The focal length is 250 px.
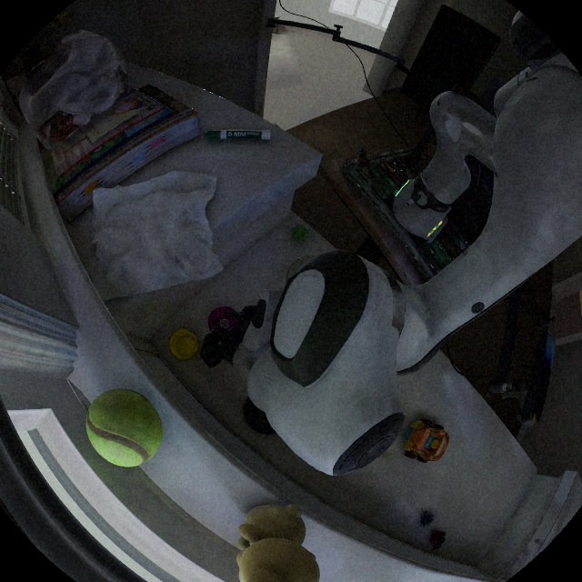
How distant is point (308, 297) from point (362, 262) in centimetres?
4.7

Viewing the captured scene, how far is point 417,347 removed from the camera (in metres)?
0.208

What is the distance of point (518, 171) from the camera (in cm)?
9.8

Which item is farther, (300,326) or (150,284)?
(150,284)

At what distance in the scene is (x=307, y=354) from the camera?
0.540ft

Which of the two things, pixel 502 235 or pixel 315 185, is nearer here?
pixel 502 235

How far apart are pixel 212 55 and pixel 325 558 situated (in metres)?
1.738

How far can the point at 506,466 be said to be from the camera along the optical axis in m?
0.450

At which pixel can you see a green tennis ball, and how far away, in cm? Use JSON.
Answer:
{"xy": [119, 412], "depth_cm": 12.8}

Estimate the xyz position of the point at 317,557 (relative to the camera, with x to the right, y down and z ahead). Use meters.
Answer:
(0.027, 0.270, 0.146)

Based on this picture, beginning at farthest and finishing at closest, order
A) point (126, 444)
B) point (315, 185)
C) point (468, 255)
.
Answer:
point (315, 185) > point (468, 255) > point (126, 444)

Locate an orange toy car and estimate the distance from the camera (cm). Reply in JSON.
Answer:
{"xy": [419, 440], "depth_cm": 41.0}

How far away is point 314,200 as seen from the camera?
1.709 metres

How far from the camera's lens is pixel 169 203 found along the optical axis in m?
0.312

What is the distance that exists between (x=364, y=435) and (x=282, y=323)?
0.103 m

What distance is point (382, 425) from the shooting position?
0.139 m

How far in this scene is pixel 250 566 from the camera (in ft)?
0.267

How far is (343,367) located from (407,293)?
0.095 m

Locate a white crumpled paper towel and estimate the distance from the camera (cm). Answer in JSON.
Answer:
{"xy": [173, 223], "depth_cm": 29.8}

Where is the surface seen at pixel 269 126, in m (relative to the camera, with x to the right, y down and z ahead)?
(-0.042, -0.325, 0.419)

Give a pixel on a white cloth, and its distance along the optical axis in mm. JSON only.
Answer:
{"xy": [93, 90], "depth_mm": 243}
